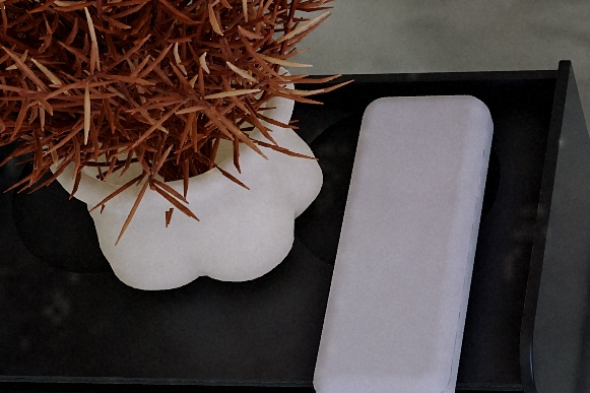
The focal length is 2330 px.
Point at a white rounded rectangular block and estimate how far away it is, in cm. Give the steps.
Pixel: (408, 256)
Endpoints: (338, 244), (473, 264)
Span in pixels = √((473 − 338)² + (264 − 244)²) = 136 px
Actual span ≈ 5.0 cm
Depth = focal length × actual span / span in pixels = 2330 × 5.0 / 136 = 85.7 cm
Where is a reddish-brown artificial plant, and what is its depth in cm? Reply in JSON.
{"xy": [164, 90], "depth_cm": 77.5}
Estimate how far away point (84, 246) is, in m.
0.909
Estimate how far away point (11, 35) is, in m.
0.780
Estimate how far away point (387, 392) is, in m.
0.815
